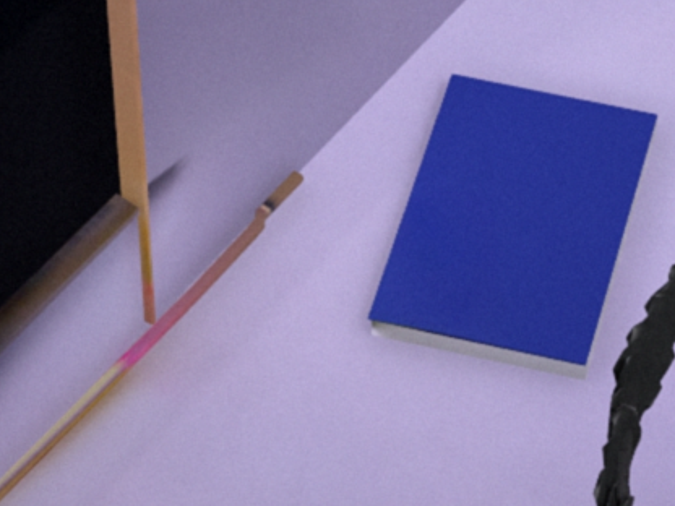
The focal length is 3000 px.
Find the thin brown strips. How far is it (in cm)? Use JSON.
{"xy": [94, 232], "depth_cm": 79.0}
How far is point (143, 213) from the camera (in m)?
0.799
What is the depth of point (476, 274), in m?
0.846
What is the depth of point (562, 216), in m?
0.859
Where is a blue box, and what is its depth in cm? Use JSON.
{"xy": [497, 153], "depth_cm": 87.3}
